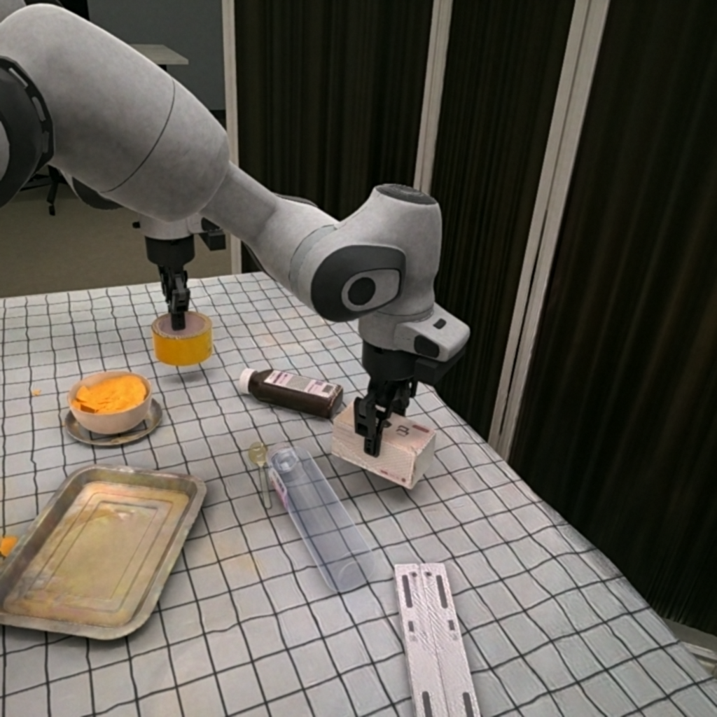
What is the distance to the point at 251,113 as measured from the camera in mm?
1641

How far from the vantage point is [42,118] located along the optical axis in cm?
45.9

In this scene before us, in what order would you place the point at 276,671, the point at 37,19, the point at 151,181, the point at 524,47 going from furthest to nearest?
the point at 524,47, the point at 276,671, the point at 151,181, the point at 37,19

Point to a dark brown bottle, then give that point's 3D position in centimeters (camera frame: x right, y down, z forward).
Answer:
[260, 386], at (-15.5, 4.4, 107.5)

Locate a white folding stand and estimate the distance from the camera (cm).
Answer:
(432, 627), 72.8 cm

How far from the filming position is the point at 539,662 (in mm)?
714

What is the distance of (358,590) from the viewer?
2.569 feet

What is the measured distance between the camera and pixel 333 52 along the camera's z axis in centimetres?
152.0

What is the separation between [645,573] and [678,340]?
0.549 m

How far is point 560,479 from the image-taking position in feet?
4.550

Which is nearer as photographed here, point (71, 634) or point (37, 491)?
point (71, 634)

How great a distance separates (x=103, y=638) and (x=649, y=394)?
98.9cm

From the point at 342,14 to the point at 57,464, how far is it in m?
1.113

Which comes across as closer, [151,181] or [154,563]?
[151,181]

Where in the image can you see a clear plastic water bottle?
[294, 479]

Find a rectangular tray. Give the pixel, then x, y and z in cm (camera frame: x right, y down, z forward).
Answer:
(57, 564), at (-34.7, 23.8, 78.3)

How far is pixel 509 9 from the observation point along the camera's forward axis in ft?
3.916

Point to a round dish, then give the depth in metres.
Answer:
[153,412], 1.050 metres

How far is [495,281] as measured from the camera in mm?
1341

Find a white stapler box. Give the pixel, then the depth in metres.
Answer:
(403, 451), 0.863 metres

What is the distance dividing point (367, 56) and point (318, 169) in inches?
11.21

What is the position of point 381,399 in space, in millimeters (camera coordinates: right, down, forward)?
(29, 50, 836)

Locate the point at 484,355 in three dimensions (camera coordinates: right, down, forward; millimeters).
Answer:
(262, -7, 1416)
